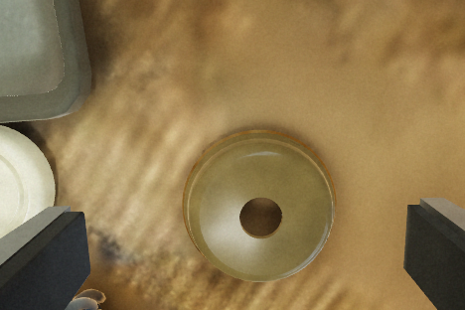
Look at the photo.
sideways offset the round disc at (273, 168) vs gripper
Right 0.8 cm.
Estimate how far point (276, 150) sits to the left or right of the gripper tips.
Right 0.9 cm.
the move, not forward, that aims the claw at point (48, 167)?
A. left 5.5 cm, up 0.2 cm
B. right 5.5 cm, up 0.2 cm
A
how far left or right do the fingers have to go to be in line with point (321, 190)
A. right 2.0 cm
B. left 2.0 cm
A
